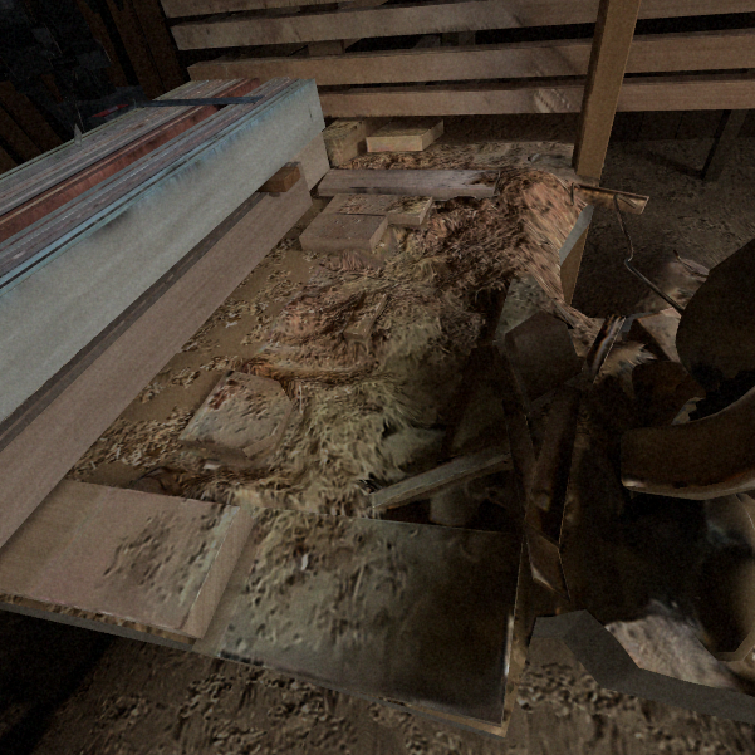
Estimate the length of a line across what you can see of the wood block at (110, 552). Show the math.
Real size: about 13.4 cm
Edges: (97, 612), (126, 488)
Size in the image = sqrt((126 - 97)^2 + (612 - 488)^2) = 127 px
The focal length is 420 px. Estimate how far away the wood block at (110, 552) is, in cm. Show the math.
Depth = focal length * real size / size in the image = 420 * 13.4 / 127 = 44.3 cm
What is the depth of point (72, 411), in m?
0.495
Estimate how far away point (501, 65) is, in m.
0.935
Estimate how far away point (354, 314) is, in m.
0.697
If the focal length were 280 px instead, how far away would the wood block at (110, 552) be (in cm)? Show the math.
Depth = focal length * real size / size in the image = 280 * 13.4 / 127 = 29.5 cm
